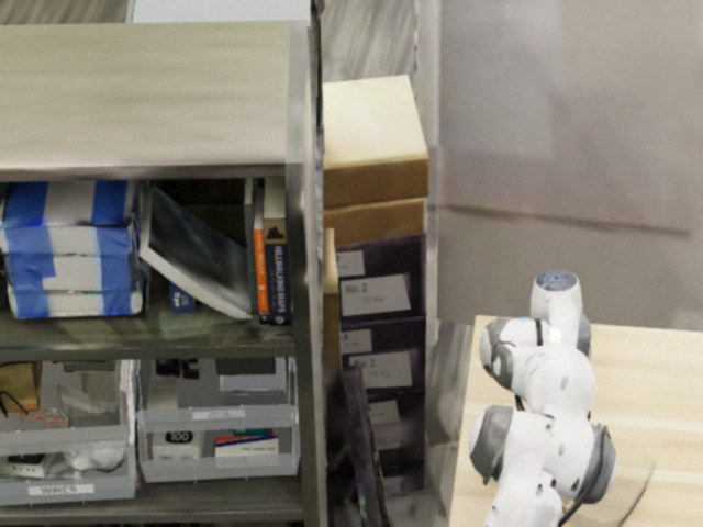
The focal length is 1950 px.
- depth of the leaning book near (169, 239): 10.1 feet
- closer to viewer the brown carton near (410, 223) vs point (17, 474): Point (17, 474)
- 3D distance between the leaning book near (169, 239) and the brown carton near (410, 223): 4.1 feet
- farther from viewpoint point (145, 176) vs point (465, 96): Point (465, 96)
- point (65, 80) camera range: 9.8 feet
- point (92, 131) z distance from camera: 9.5 feet
- point (465, 96) to point (614, 320) straight line: 2.4 feet
- sensor-to-point (417, 158) distance: 13.6 feet
